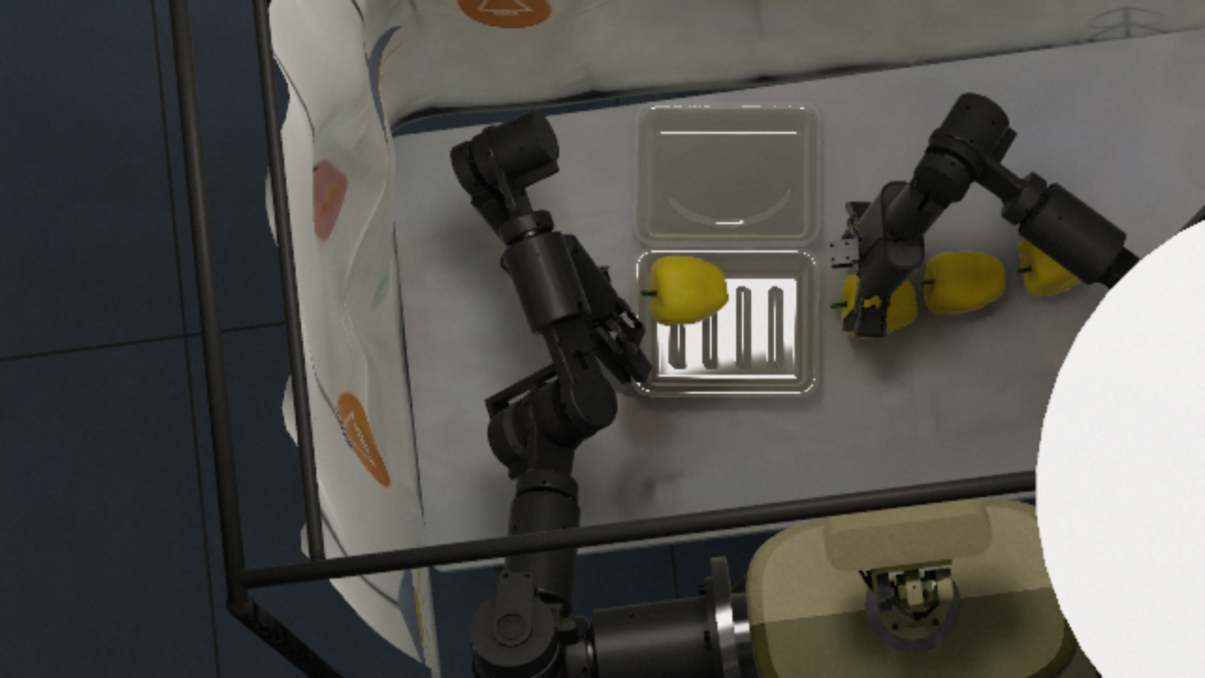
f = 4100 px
**Would you mind estimating how wide the yellow pepper near (671, 277) is?**
Maybe 10 centimeters.

**the depth at the yellow pepper near (671, 277)?**
The camera is 451 centimeters from the yellow pepper near (671, 277).

**Taking depth into account, what's the distance between the clear plastic box near (729, 204) and the yellow pepper near (671, 277)?**
Close to 13 centimeters.

